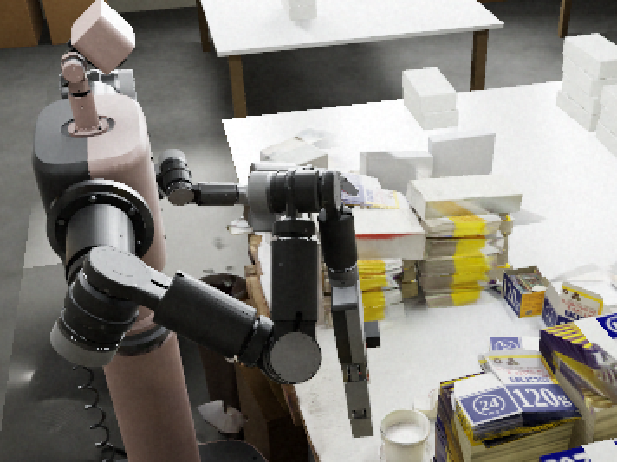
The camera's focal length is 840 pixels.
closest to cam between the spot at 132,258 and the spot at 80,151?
the spot at 132,258

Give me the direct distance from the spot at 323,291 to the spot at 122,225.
2.0 feet

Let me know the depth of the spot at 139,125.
4.8 feet

